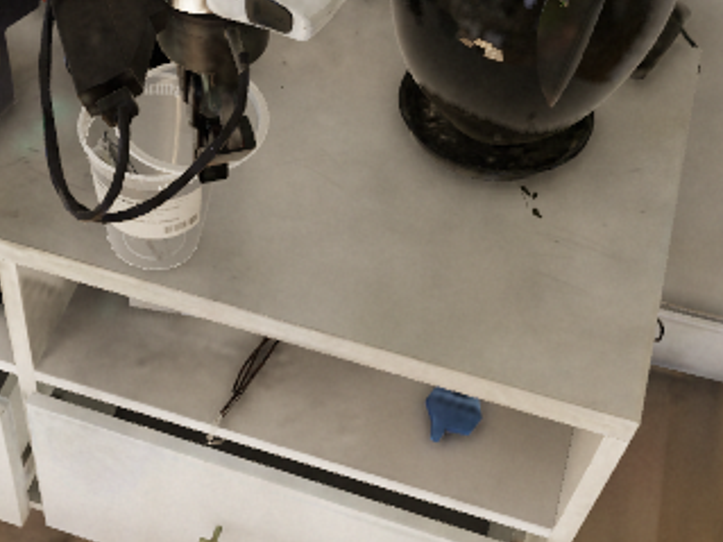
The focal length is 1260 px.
What is the depth separation between the brown spectacles at pixel (214, 432) and the spot at pixel (644, 454), the farther of the two?
22.0 inches.
Estimate depth: the spot at pixel (400, 332).
41.2 inches.
Where along the depth axis is the spot at pixel (168, 275), counting from the camera?
41.5 inches.
How far away does the spot at pixel (78, 289) sit from the point where this was shot?
50.5 inches.
